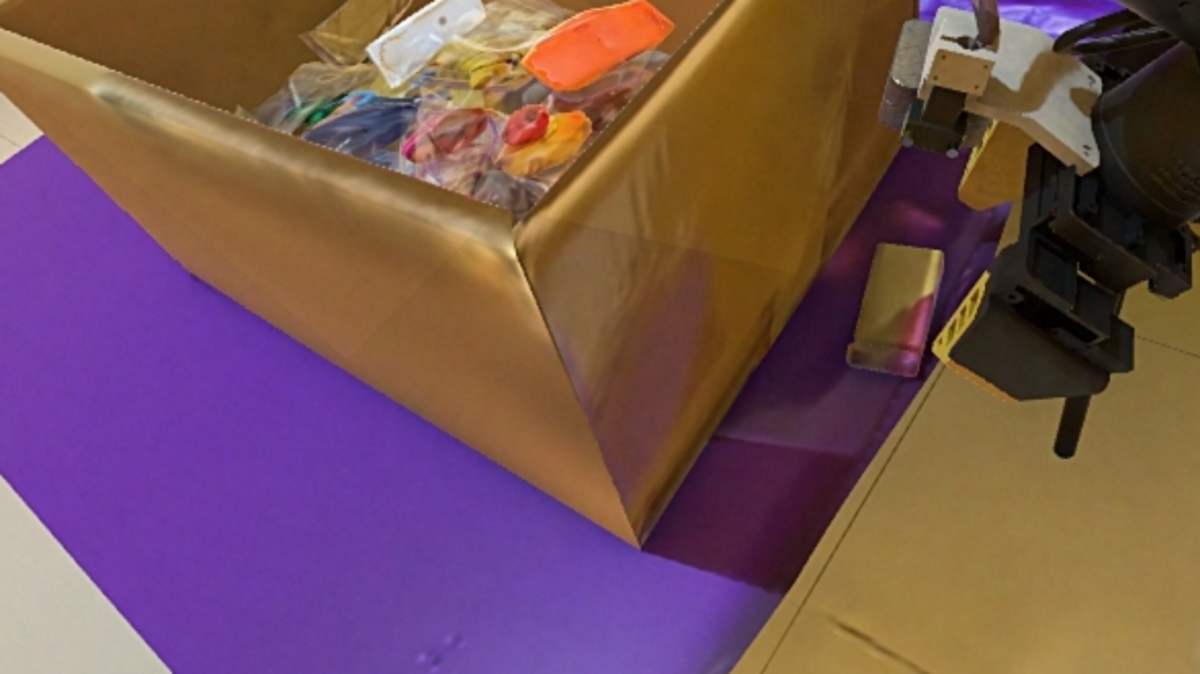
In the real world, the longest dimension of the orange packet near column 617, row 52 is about 8.6 centimeters.
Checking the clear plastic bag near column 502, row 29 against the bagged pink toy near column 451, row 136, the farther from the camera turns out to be the clear plastic bag.
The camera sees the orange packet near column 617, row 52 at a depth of 51.1 centimeters.
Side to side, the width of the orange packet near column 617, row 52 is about 4.7 centimeters.
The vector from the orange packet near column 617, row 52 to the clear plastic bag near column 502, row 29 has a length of 7.9 centimeters.
